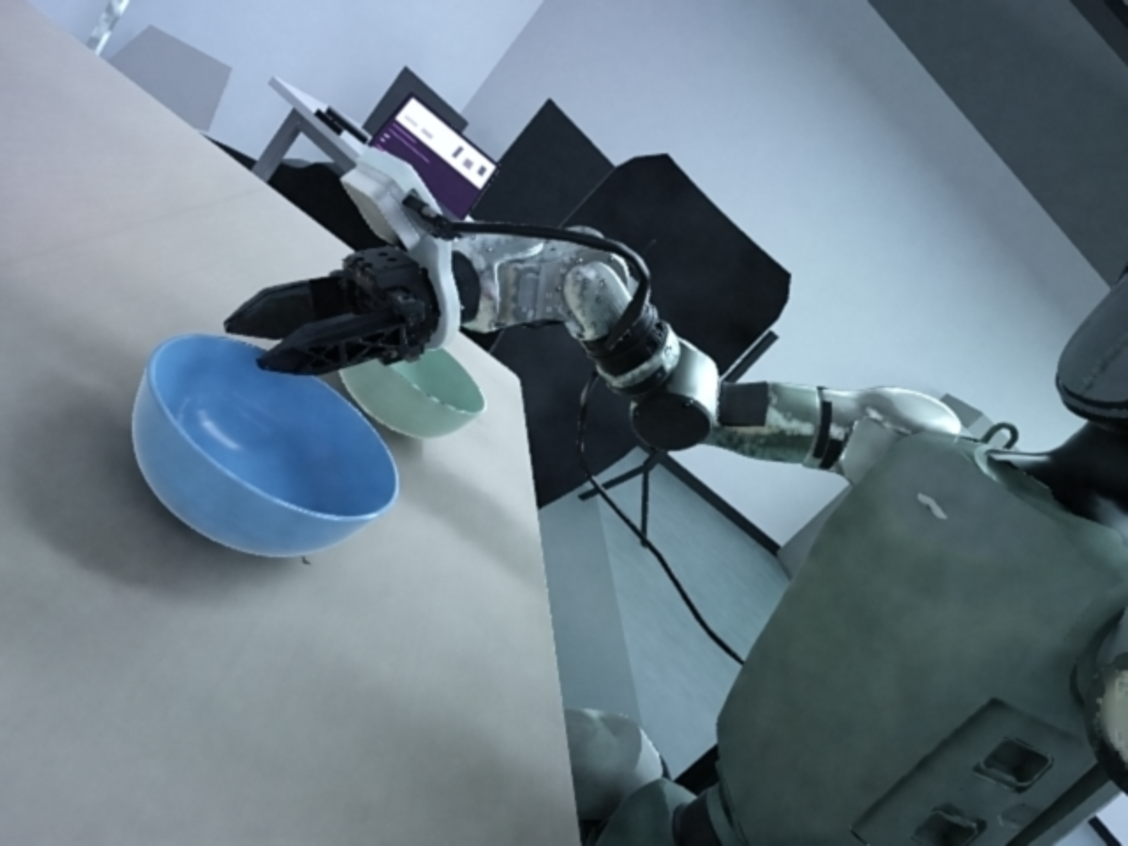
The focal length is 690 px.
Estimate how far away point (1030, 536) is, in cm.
36.2
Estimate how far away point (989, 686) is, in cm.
34.5
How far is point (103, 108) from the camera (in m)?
0.66
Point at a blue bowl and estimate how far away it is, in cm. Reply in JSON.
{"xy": [304, 497], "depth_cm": 38.7}
